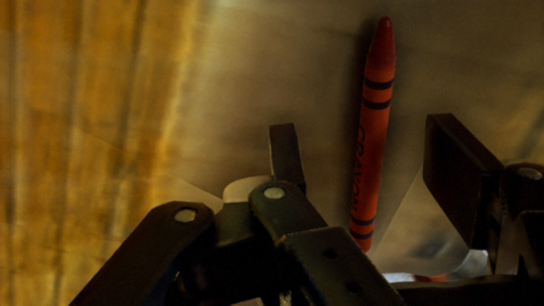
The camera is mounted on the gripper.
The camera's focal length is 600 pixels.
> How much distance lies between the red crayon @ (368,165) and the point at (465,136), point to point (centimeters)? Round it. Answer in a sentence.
The distance separating the red crayon @ (368,165) and the point at (465,136) is roughly 3 cm.
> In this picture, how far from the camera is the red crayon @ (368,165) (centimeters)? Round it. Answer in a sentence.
From the look of it, the red crayon @ (368,165) is 18 cm from the camera.
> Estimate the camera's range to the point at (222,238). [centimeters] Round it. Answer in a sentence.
Along the camera's viewing axis, the point at (222,238) is 12 cm out.
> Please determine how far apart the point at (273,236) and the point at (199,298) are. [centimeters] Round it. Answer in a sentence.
Measured in 3D, the distance from the point at (273,236) to the point at (199,298) is 2 cm.
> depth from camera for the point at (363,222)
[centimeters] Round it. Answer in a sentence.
The point at (363,222) lies at roughly 19 cm from the camera.
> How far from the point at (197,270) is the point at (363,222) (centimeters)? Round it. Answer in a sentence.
The 3D distance between the point at (363,222) and the point at (197,270) comes to 9 cm.
